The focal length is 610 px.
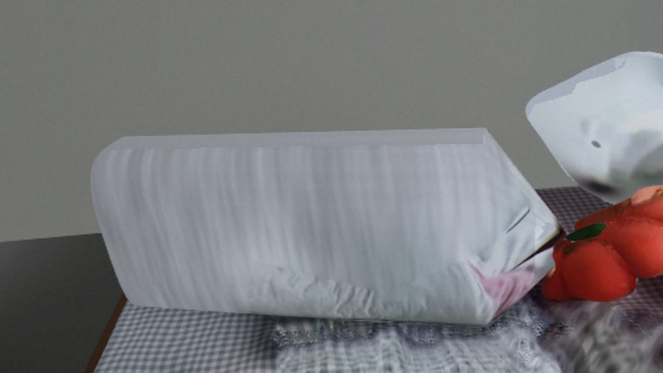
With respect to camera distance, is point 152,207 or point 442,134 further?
point 152,207

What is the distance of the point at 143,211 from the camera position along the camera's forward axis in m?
1.35

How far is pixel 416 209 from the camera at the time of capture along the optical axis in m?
1.16

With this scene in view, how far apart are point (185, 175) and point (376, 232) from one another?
423mm

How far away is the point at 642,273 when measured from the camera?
1.24 m

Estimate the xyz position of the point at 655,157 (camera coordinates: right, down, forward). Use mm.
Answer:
(755, -68, 1429)

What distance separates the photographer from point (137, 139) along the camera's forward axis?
1450 mm

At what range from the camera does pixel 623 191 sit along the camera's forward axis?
1544 mm

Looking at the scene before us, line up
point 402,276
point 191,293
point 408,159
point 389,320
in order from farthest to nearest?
point 191,293 → point 389,320 → point 402,276 → point 408,159

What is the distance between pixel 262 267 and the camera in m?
1.33

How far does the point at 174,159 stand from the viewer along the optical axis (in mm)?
1323

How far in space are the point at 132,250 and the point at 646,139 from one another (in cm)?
121.6

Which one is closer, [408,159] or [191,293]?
[408,159]

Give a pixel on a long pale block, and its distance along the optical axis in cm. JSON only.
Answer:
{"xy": [246, 231], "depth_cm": 129.5}

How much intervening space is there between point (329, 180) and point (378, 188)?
0.10m

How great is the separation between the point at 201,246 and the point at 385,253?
413 mm

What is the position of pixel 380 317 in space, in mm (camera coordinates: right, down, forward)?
(105, 285, 1330)

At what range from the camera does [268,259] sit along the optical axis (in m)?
1.32
